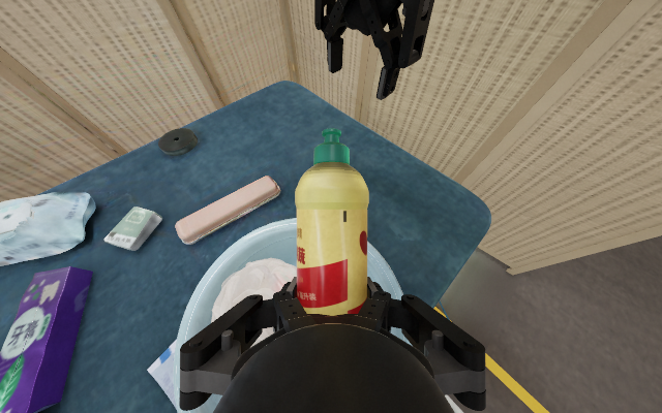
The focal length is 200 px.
Prompt: Is the pink case seen at (267, 187) within a radius of 10cm around the gripper fingertips?
(A) Yes
(B) No
Response: (B) No

Prompt: Is the purple toothpaste box seen at (60, 299) within a radius of 70cm around the gripper fingertips?
(A) No
(B) Yes
Response: (B) Yes

